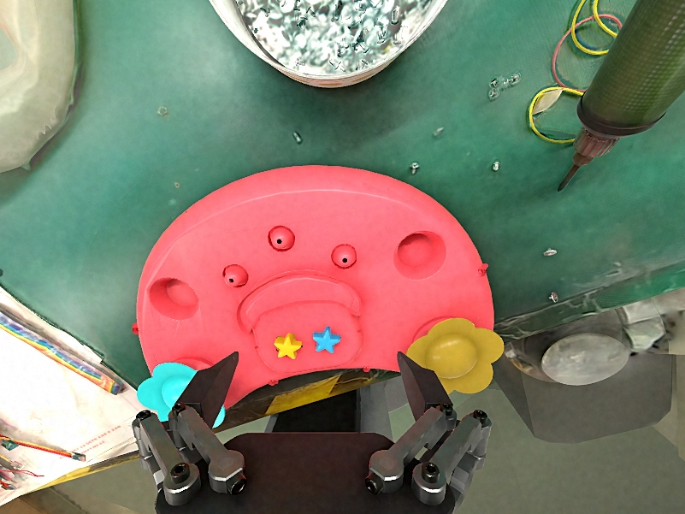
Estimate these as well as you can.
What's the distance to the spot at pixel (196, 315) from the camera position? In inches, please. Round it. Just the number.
10
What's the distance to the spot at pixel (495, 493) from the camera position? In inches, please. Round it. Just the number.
53
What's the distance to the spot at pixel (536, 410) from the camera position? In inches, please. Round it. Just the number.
29
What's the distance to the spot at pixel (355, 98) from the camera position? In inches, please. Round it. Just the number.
9
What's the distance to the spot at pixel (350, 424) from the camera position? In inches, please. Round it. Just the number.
16
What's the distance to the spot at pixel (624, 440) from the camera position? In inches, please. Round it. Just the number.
49
